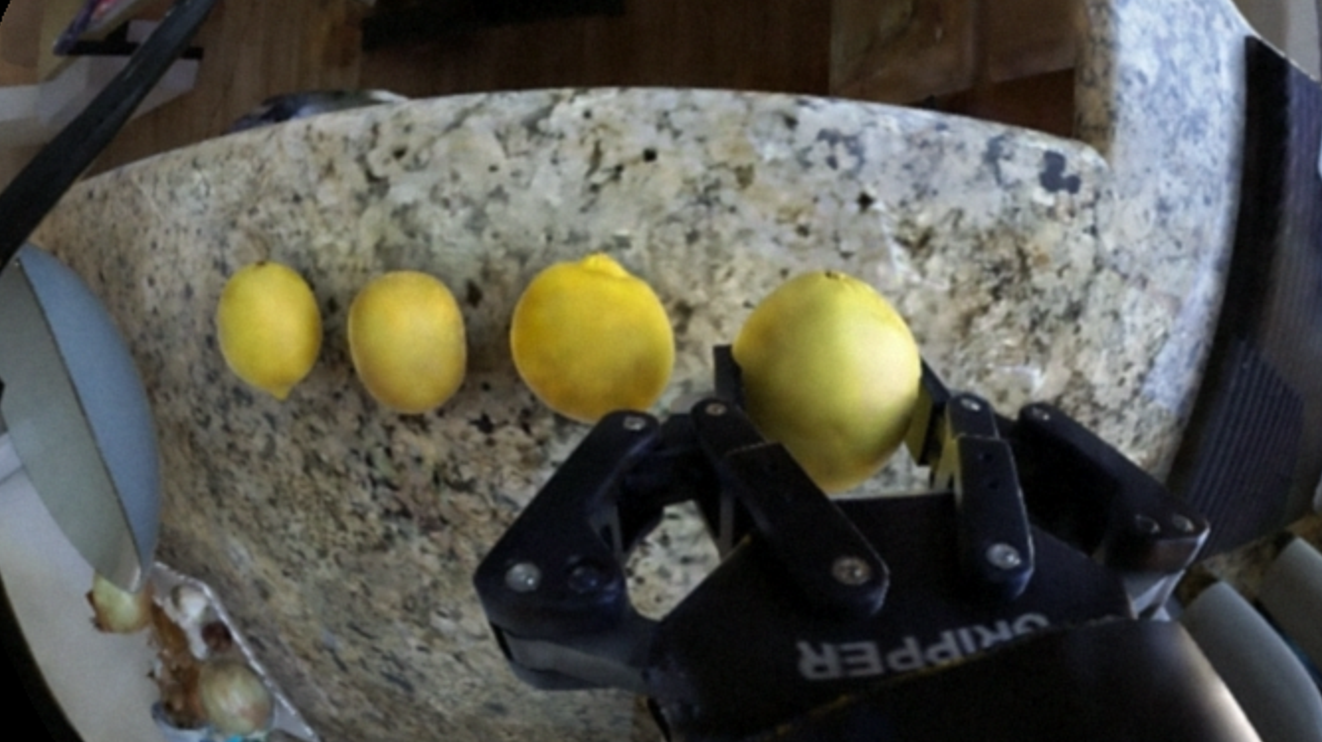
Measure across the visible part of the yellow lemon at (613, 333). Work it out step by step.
Physical size ≈ 5.9 cm
Edges: (514, 362), (667, 318)
Apparent size = sqrt((667 - 514)^2 + (362 - 318)^2) = 159 px
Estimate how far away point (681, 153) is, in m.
0.214
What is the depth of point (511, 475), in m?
0.263
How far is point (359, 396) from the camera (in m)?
0.249
